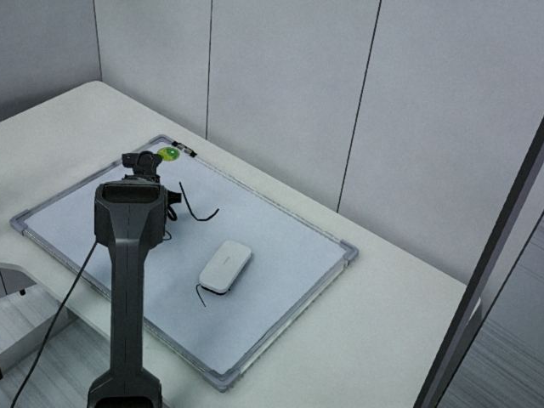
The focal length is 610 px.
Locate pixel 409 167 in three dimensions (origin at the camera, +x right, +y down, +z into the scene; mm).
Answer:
(280, -75, 1236)

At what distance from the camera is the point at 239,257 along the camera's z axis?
47.66 inches

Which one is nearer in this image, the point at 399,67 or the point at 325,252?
the point at 399,67

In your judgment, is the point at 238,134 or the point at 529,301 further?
the point at 529,301

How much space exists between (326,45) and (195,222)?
1.517 feet

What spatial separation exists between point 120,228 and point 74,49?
1.002 metres

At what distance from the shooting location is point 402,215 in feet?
4.304

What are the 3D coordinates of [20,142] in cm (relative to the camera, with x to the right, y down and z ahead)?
(-61.4, -15.1, 148.1)

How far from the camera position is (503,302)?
2253 millimetres

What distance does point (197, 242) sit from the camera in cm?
127.0

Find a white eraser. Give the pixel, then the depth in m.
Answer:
(219,263), 1.192 m

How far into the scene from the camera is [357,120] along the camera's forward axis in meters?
1.268

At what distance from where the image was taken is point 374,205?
1.353 meters

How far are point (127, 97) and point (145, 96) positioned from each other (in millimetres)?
65

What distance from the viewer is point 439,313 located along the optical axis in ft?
3.981

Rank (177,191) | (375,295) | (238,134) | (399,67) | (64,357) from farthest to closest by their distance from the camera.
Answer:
(64,357), (238,134), (177,191), (375,295), (399,67)

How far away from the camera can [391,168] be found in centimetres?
126.9

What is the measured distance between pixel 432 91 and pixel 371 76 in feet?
0.431
